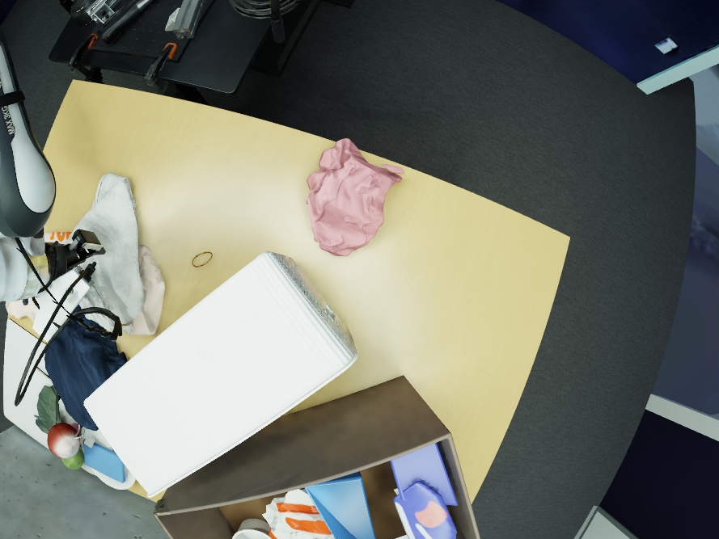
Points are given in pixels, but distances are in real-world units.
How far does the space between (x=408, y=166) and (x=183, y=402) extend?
127.0cm

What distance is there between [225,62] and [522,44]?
1.577 metres

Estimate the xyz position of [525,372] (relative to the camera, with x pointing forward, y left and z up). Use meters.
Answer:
(0.730, -0.374, -0.235)

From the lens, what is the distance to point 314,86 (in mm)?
1372

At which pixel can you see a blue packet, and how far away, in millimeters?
(421,503), 446 millimeters

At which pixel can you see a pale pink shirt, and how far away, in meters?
(151,317), 0.630 meters

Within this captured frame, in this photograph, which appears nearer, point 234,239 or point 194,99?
point 234,239

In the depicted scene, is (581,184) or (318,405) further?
(581,184)

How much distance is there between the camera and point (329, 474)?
16.73 inches

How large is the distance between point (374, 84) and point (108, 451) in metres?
1.574

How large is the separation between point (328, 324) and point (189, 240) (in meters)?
0.391

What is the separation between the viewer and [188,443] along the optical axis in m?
0.380

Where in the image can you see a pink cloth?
(353, 212)

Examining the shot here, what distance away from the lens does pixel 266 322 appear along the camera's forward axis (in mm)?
392

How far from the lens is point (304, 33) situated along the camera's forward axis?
135.6 centimetres

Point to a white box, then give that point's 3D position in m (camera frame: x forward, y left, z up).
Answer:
(216, 346), at (0.387, 0.166, -0.088)

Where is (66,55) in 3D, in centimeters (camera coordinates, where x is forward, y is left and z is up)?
(57.8, 74.7, 53.9)

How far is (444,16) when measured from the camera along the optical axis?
1421 millimetres

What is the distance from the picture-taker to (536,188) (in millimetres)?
1497

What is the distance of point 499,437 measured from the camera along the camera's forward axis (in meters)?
0.730

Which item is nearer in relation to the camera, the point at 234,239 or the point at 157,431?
the point at 157,431
